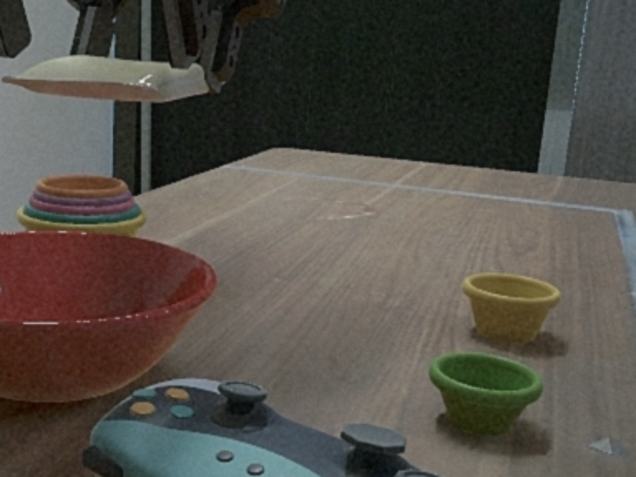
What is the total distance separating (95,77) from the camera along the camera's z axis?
1.286 ft

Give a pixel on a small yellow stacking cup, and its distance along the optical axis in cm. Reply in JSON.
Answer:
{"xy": [495, 306], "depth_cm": 53.4}

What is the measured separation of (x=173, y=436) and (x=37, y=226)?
0.293 metres

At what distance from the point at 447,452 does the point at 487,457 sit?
0.017 metres

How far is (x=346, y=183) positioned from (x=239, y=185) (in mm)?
133

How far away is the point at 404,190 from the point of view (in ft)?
3.382

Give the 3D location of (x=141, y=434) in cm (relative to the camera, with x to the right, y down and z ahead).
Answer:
(-5.8, 6.5, 28.7)

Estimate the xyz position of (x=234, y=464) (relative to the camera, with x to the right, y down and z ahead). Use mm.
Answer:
(-26, 70, 274)

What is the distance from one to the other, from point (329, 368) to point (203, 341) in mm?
75

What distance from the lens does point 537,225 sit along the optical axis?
892 millimetres

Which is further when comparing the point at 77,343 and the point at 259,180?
the point at 259,180

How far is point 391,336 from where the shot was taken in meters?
0.540

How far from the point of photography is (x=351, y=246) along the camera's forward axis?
29.55 inches

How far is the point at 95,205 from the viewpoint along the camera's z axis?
1.800 ft

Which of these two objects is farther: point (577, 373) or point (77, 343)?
point (577, 373)

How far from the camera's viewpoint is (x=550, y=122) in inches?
89.07

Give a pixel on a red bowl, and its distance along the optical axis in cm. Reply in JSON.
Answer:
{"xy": [136, 299], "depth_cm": 48.6}

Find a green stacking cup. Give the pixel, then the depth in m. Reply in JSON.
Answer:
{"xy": [502, 388], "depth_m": 0.442}

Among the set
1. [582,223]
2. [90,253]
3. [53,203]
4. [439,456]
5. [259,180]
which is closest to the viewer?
[439,456]

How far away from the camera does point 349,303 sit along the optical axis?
59.8 centimetres

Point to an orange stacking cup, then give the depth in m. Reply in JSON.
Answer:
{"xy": [77, 181], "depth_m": 0.600}
